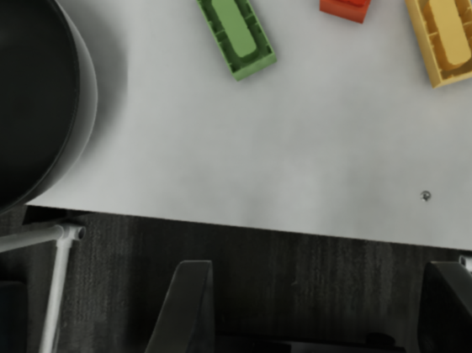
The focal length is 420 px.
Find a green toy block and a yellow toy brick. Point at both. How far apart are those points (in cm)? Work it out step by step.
Green toy block: at (224, 3), depth: about 28.4 cm
Yellow toy brick: at (443, 57), depth: about 27.1 cm
Gap in the image plane: about 14.7 cm
Depth gap = 28.4 - 27.1 = 1.3 cm
Distance = sqrt(gap in the image plane^2 + depth gap^2) = sqrt(14.7^2 + 1.3^2) = 14.8 cm
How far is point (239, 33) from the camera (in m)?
0.282
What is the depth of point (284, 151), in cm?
29.9
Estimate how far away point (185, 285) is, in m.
0.077
